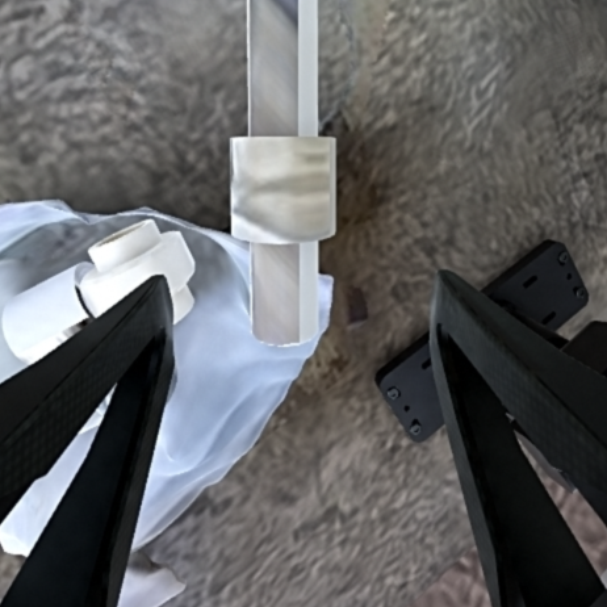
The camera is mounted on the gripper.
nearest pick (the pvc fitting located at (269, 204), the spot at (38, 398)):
The spot at (38, 398)
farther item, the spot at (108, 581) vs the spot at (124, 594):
The spot at (124, 594)
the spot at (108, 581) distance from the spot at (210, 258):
0.221 meters
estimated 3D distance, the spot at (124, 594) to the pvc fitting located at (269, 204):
0.266 meters
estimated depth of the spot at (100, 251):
0.222 meters
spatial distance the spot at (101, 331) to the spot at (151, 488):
0.229 meters
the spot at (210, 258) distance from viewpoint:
0.289 meters
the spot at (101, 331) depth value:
0.077 meters
